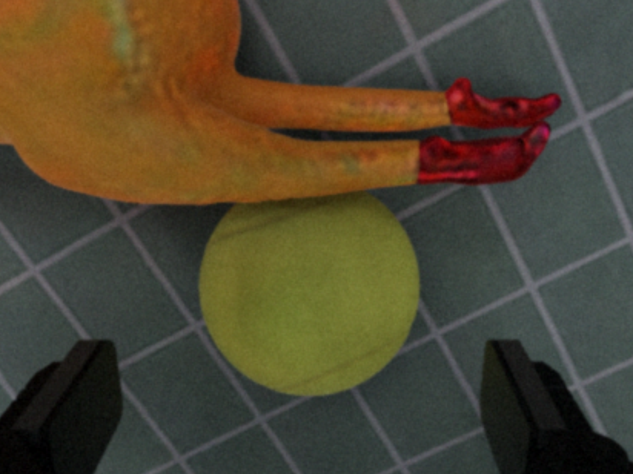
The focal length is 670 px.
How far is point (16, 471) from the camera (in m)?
0.106
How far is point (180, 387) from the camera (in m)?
0.258
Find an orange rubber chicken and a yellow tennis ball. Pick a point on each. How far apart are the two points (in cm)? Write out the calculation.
Orange rubber chicken: pixel (109, 83), depth ≈ 15.4 cm
Yellow tennis ball: pixel (297, 316), depth ≈ 17.3 cm
Offset across the image ≈ 6.9 cm
Depth offset = 17.3 - 15.4 = 1.9 cm
Straight-line distance = √(offset across the image² + depth offset²) = √(6.9² + 1.9²) = 7.2 cm
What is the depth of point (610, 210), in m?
0.232
